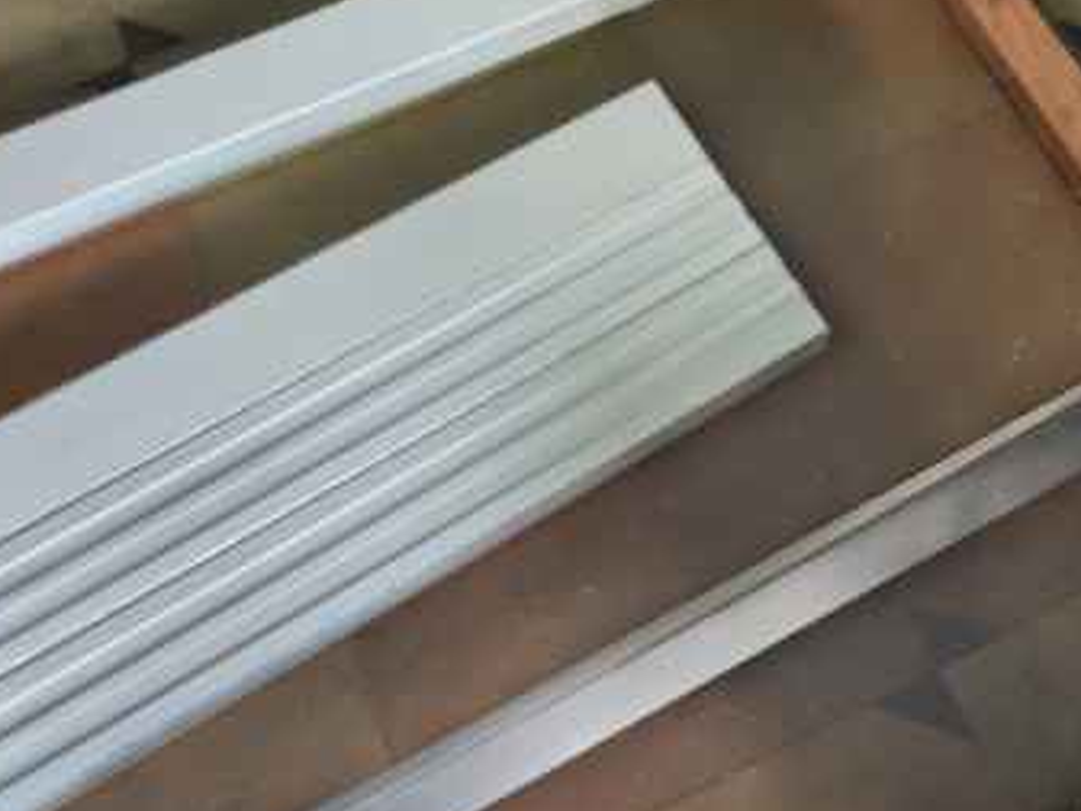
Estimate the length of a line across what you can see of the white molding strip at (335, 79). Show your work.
Physical size: about 8.4 cm
Edge pixels: (309, 13), (355, 128)
Size in pixels = sqrt((355 - 309)^2 + (128 - 13)^2) = 124 px
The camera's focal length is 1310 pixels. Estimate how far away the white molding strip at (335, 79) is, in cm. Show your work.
Distance = focal length * physical size / size in pixels = 1310 * 8.4 / 124 = 88.7 cm
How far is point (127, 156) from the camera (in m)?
0.865
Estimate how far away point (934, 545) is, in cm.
76.2
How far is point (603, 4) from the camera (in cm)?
92.2
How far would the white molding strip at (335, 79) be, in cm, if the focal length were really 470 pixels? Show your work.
Distance = focal length * physical size / size in pixels = 470 * 8.4 / 124 = 31.8 cm
